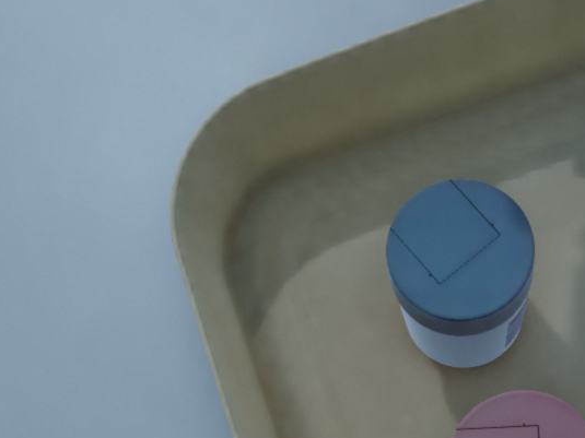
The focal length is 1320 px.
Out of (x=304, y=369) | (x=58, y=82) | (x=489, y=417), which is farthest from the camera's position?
(x=58, y=82)

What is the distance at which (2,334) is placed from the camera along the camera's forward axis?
21.22 inches

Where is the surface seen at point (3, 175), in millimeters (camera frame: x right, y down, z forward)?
(-121, -18, 561)

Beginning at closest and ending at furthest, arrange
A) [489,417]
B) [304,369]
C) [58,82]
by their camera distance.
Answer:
1. [489,417]
2. [304,369]
3. [58,82]

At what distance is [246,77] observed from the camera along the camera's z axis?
560 millimetres

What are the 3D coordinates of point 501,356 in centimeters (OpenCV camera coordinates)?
(8.0, 5.3, 50.1)

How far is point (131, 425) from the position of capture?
20.45 inches

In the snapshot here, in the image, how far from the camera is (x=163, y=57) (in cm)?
56.9

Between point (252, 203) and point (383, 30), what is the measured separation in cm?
9.6

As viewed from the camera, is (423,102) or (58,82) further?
(58,82)

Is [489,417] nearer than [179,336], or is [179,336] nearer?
[489,417]

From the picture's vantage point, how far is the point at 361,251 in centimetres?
52.3

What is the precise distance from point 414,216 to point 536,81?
0.388 ft

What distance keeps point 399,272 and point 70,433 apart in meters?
0.165

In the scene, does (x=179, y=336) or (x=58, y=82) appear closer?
(x=179, y=336)

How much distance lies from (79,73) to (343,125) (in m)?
0.127

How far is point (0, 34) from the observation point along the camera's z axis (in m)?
0.583

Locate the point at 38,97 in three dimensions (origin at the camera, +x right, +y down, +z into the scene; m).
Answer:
(-0.107, -0.051, 0.571)

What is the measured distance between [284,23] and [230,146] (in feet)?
0.320

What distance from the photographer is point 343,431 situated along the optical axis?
500 millimetres

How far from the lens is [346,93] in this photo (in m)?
0.492

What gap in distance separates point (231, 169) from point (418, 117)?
81 mm

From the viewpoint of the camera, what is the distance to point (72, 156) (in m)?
0.560
